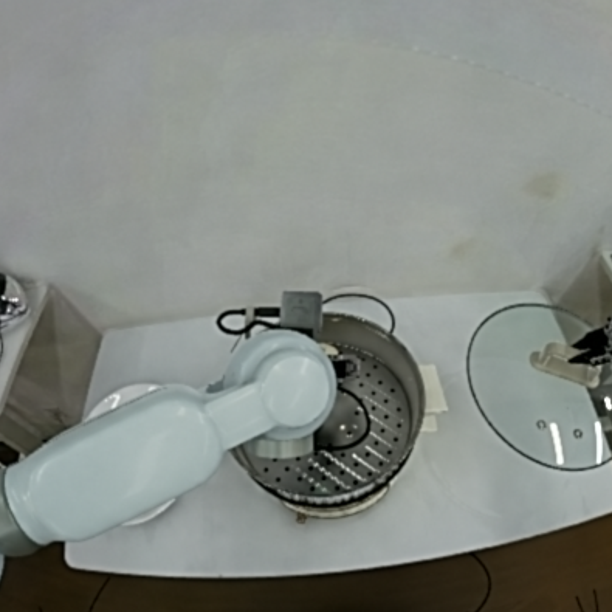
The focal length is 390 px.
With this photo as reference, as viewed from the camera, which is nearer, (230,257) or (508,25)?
(508,25)

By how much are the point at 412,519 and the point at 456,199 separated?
2.046 feet

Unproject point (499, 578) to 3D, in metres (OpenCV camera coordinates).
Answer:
(0.673, 0.963, 1.003)

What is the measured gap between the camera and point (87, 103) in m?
0.543

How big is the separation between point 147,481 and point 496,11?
2.417 ft

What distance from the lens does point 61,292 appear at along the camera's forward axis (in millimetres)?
862

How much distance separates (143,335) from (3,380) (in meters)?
0.377

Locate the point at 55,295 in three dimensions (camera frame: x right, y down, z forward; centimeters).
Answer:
(-65.1, -5.6, 86.7)

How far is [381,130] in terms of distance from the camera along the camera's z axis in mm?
625

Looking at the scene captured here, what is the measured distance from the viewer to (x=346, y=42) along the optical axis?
1.667 ft

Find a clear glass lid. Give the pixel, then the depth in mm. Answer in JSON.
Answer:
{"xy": [510, 357], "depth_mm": 476}

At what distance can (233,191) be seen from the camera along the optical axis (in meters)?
0.712

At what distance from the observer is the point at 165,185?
0.688m

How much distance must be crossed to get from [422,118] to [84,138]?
1.947 ft

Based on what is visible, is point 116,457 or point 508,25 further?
point 508,25

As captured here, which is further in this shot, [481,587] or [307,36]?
[481,587]

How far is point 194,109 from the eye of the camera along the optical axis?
1.914ft

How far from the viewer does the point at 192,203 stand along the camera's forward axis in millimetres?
726
